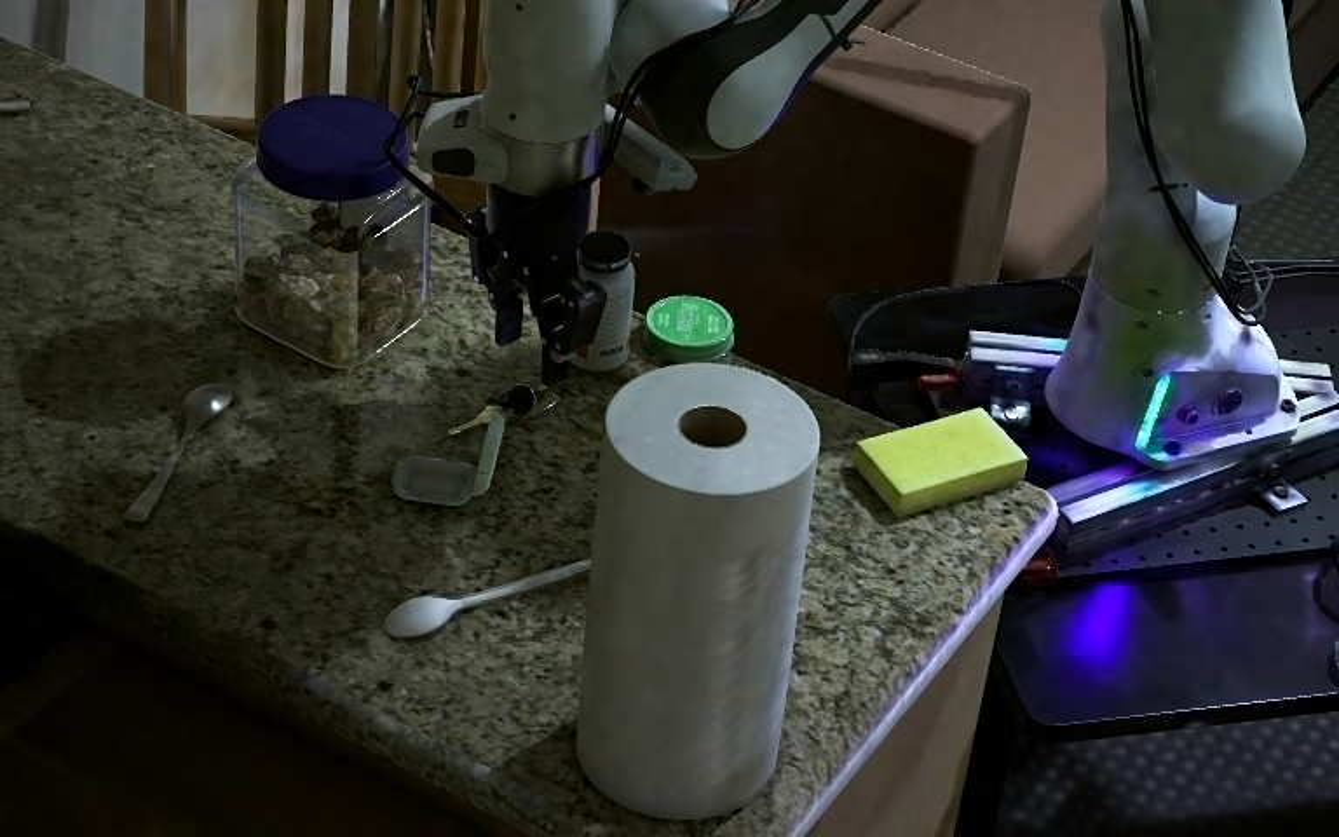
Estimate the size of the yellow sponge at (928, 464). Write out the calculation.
Physical size ~ 11.9 cm
Endpoints: (868, 482), (1012, 439)
Size in the image = sqrt((1012 - 868)**2 + (482 - 439)**2) = 150 px
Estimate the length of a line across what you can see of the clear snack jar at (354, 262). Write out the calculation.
Physical size ~ 15.1 cm
Endpoints: (235, 261), (430, 264)
Size in the image = sqrt((430 - 235)**2 + (264 - 261)**2) = 195 px
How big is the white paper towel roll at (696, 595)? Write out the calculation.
Physical size ~ 30.7 cm
Endpoints: (676, 819), (718, 364)
Size in the image = sqrt((718 - 676)**2 + (819 - 364)**2) = 457 px
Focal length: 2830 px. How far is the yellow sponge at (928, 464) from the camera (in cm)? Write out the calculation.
Depth = focal length * physical size / size in the image = 2830 * 11.9 / 150 = 224.5 cm
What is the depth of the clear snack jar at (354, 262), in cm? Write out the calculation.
Depth = focal length * physical size / size in the image = 2830 * 15.1 / 195 = 219.1 cm
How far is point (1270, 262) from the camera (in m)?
2.79
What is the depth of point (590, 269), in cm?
216.3
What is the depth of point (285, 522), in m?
2.05
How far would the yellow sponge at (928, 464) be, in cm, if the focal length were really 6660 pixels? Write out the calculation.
Depth = focal length * physical size / size in the image = 6660 * 11.9 / 150 = 528.4 cm
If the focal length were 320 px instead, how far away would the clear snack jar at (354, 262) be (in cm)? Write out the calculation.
Depth = focal length * physical size / size in the image = 320 * 15.1 / 195 = 24.8 cm
